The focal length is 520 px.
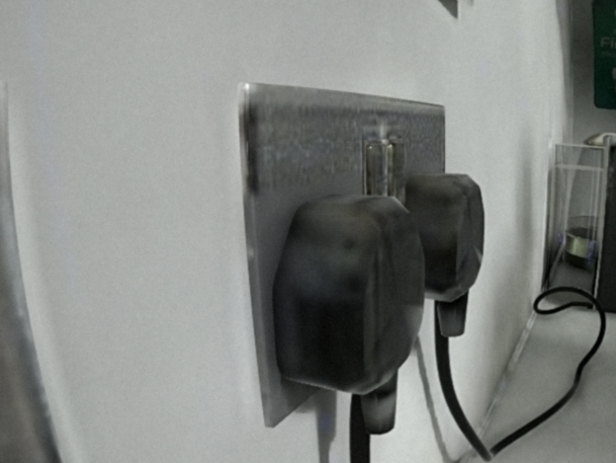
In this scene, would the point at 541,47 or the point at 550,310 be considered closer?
the point at 541,47

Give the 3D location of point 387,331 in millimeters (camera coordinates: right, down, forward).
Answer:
(21, 26, 130)

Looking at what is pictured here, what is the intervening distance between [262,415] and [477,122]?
0.759 feet

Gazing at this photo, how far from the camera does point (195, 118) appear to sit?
103 mm

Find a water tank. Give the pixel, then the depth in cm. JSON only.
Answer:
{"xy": [587, 178], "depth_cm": 60.1}

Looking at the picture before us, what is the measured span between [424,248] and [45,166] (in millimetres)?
138

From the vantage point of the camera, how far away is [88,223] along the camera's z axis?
0.271 feet

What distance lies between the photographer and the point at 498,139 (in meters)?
0.348

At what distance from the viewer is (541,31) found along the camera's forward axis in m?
0.544

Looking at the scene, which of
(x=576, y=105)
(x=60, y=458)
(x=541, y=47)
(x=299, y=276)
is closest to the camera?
(x=60, y=458)

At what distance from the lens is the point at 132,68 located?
0.287 feet

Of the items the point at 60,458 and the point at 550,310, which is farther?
the point at 550,310

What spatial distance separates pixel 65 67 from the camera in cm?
7.6

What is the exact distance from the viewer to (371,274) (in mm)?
119

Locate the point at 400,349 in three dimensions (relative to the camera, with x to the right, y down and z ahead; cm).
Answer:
(2.5, 3.3, 13.9)

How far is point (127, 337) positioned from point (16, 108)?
45 mm

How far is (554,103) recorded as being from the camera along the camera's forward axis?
0.696 m

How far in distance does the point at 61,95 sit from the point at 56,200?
1.7cm
